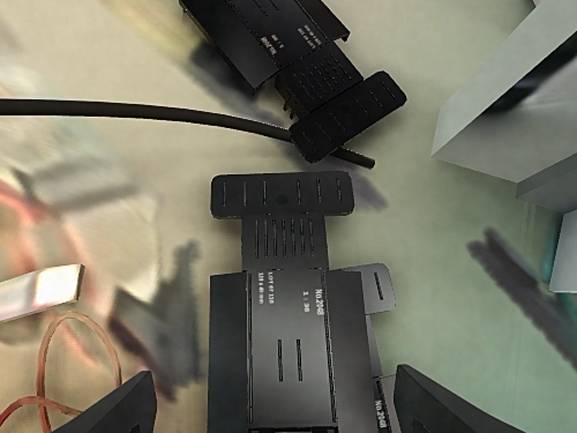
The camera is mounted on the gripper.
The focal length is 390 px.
- Checking: how far is the flat stepped component at pixel (279,401) from my camera right now?
[A] 105 millimeters [B] 32 millimeters [C] 58 millimeters [D] 18 millimeters
- A
- Which is nearer in depth, the surface at (521,293) or the white rectangular block at pixel (62,291)?
[A] the white rectangular block at pixel (62,291) [B] the surface at (521,293)
- A
- Looking at this photo, what's the depth of the surface at (255,73)?
[A] 153 millimeters [B] 316 millimeters
- A
- Can you tell me which is farther away, the surface at (132,174) or the surface at (440,178)?
[A] the surface at (440,178) [B] the surface at (132,174)
- A
- is the surface at (95,56) further away than 400 millimeters from cam
[A] Yes [B] No
- B
- Where along the depth axis is the surface at (547,121), counting from the camera?
[A] 260 millimeters [B] 135 millimeters [C] 497 millimeters [D] 953 millimeters
- B
- Could you estimate how far the surface at (193,64) is from the camera?
[A] 164 millimeters [B] 341 millimeters
- A
- If you measured straight from the flat stepped component at pixel (279,401) to the white rectangular block at pixel (62,291) with a ruler, what would you get?
[A] 41 millimeters [B] 81 millimeters
- B
